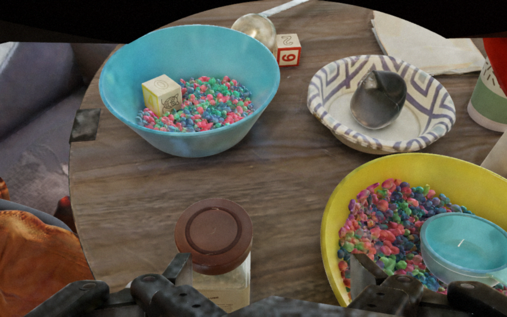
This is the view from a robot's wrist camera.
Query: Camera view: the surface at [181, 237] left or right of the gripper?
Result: left
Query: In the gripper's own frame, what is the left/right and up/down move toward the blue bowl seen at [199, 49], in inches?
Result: left by 2.8in, up by 6.7in
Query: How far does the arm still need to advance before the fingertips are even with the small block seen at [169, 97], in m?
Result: 0.220m
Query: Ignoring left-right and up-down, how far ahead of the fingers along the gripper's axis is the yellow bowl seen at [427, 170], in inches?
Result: 5.1in
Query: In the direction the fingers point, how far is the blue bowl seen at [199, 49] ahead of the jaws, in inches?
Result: 10.4in
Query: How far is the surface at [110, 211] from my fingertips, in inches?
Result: 8.4in
